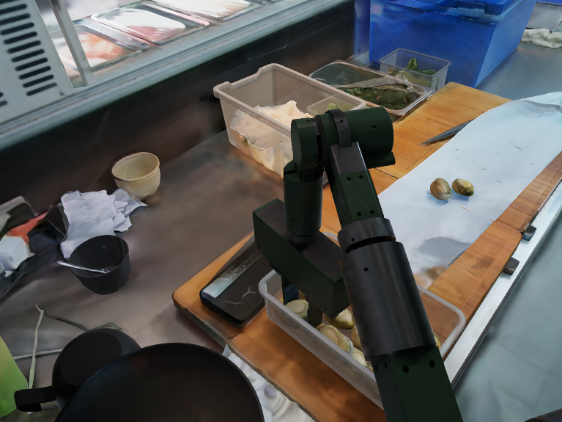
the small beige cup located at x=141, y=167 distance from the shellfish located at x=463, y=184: 68.1 centimetres
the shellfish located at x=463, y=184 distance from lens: 85.7 centimetres
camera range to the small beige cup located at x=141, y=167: 98.1 centimetres
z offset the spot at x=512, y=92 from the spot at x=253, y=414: 82.9 centimetres
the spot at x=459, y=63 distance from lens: 125.9 centimetres
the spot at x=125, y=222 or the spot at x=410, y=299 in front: the spot at x=410, y=299
